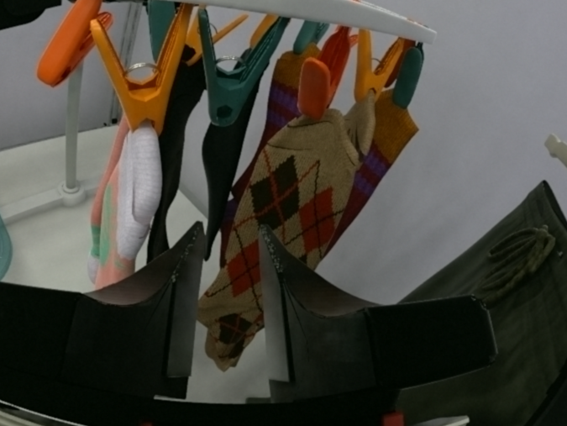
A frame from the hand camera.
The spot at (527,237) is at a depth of 20.5 centimetres.
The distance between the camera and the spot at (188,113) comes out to 24.4 centimetres.
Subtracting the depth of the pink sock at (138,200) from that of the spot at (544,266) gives 3.6 centimetres.
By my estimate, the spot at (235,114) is 14.3 centimetres from the camera.
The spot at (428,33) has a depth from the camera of 21.0 centimetres.
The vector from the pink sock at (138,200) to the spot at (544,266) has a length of 22.4 centimetres.
